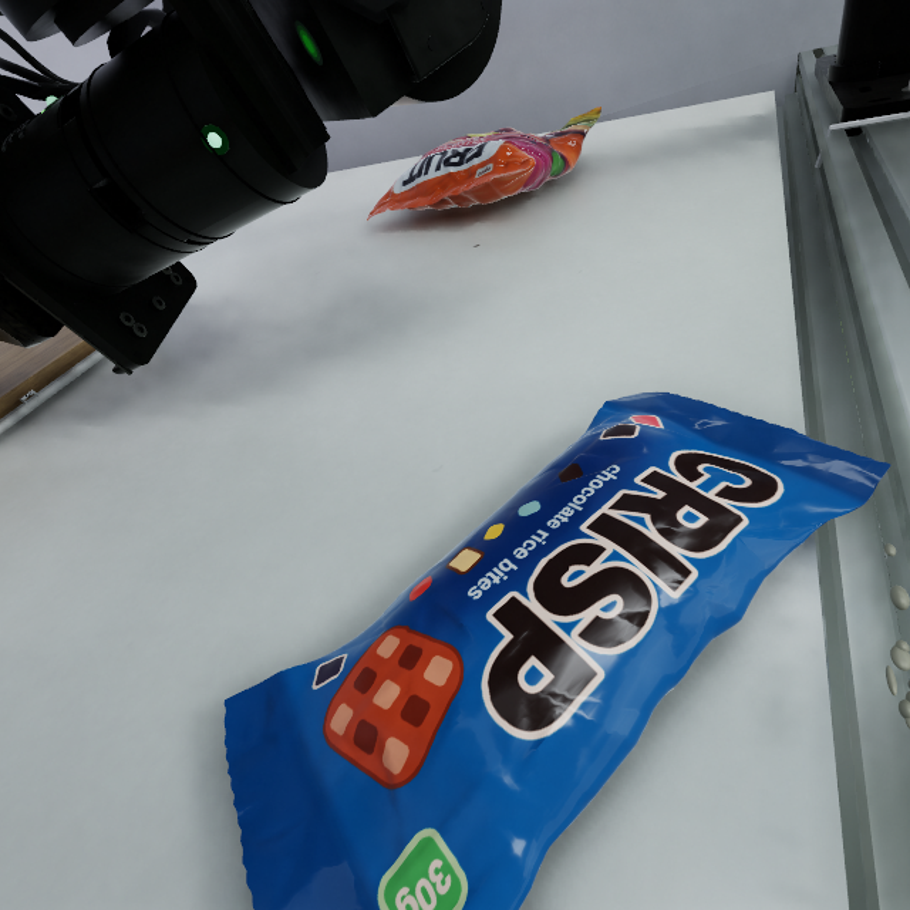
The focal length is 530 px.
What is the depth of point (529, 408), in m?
0.179
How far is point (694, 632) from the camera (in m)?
0.088
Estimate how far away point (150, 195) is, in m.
0.170
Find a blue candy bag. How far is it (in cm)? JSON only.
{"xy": [543, 647], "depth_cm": 8.6}
